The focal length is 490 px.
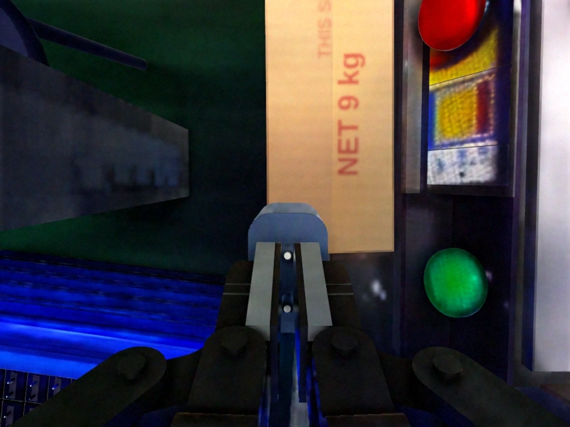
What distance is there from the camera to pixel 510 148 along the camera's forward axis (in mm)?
234

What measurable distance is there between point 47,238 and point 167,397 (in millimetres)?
1074

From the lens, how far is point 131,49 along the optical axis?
1011mm

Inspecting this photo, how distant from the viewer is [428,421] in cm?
8.6

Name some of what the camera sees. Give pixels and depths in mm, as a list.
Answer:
- brown cardboard [354, 165]: 305 mm
- green button [463, 291]: 262 mm

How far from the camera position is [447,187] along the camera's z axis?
27.7 centimetres

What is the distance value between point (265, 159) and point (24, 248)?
55.3 centimetres

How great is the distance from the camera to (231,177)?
3.370 feet

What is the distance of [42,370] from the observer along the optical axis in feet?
1.675

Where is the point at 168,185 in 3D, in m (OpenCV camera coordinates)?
(-0.206, -0.050, 0.856)

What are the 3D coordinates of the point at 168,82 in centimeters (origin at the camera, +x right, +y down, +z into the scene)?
(-24.2, -27.5, 101.4)

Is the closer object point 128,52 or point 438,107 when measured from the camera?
point 438,107

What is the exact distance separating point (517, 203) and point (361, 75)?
0.399ft

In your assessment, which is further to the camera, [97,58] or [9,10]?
[97,58]

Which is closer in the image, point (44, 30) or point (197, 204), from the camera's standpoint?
point (44, 30)

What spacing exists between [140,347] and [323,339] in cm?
3.5

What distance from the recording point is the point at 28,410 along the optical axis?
1.757ft

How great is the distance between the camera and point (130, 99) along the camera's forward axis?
1.018 meters
